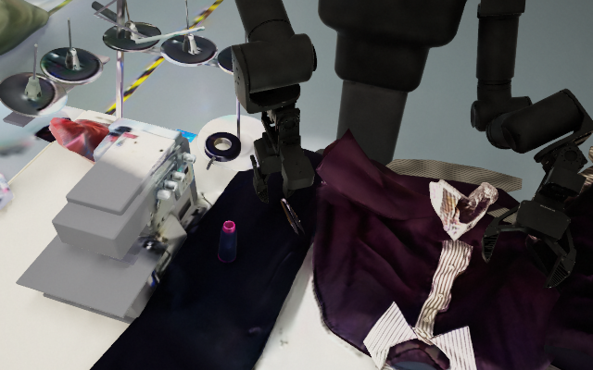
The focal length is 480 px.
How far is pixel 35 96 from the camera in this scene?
1.02 m

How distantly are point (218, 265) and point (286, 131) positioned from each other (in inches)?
13.89

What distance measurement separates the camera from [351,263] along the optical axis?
40.65 inches

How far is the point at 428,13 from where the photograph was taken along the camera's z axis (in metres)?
1.06

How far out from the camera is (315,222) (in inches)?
44.18

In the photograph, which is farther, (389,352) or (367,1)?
(367,1)

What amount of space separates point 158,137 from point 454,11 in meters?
0.69

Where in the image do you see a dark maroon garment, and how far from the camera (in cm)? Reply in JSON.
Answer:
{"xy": [384, 197], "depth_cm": 108.8}

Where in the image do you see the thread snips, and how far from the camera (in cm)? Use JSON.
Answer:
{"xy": [285, 210], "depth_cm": 111.6}

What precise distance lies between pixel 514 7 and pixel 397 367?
0.76 meters

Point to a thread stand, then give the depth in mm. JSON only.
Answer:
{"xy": [24, 97], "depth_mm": 1017}

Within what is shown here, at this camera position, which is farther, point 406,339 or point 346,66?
point 346,66

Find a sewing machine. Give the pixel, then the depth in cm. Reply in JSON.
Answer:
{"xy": [116, 250], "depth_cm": 84.5}

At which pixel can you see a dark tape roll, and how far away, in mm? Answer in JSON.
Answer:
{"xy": [221, 156], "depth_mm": 1100}

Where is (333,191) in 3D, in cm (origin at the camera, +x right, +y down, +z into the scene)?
(8.8, 1.5, 115.7)

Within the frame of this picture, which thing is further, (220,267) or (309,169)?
(220,267)

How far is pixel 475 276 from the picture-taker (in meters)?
1.02

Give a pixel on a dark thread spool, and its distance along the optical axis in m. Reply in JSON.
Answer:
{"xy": [227, 235], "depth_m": 0.946}

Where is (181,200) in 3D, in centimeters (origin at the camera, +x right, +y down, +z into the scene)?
(-25.5, 3.4, 106.2)

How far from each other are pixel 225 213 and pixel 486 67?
0.69 metres

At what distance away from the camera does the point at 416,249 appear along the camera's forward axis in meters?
1.07

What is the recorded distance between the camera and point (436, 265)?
1054mm

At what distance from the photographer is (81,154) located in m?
1.14
